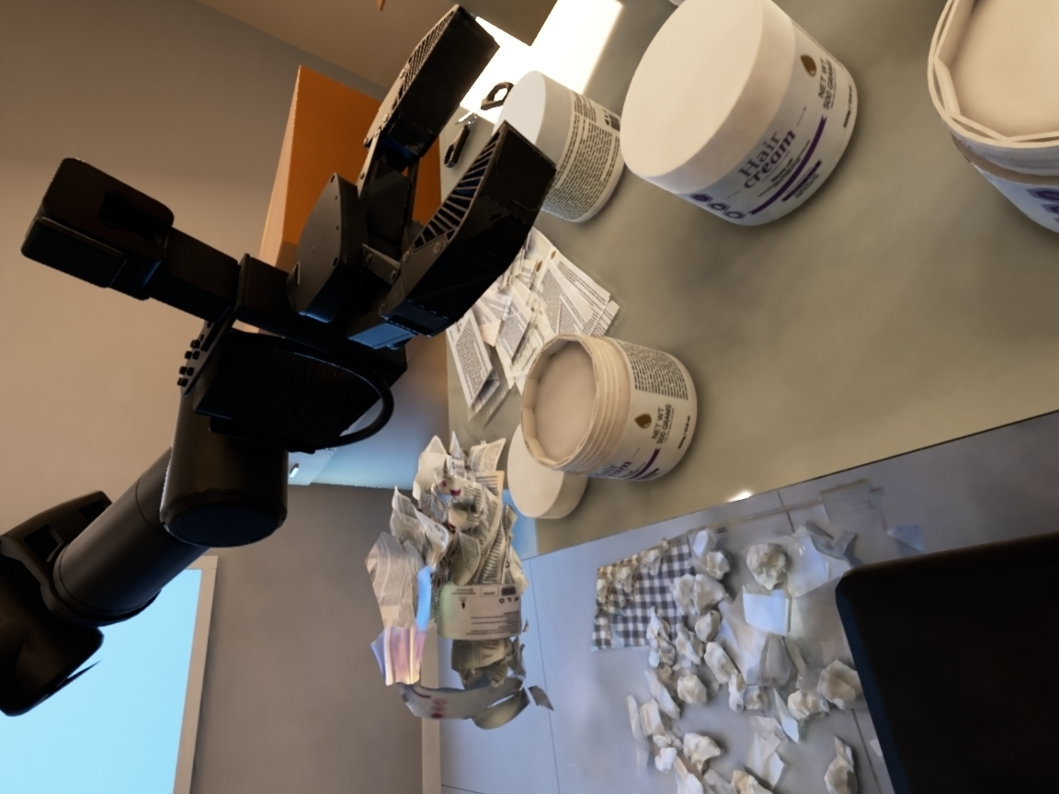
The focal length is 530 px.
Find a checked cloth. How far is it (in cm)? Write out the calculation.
Position in the image: (641, 577)
Edges: (637, 554), (646, 645)
Span in pixels = √((646 - 637)² + (645 - 554)²) = 91 px
True span ≈ 23.3 cm
Distance = focal length × true span / span in pixels = 530 × 23.3 / 91 = 135.7 cm
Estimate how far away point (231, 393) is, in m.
0.302
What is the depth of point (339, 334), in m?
0.277
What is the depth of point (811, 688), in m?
0.982
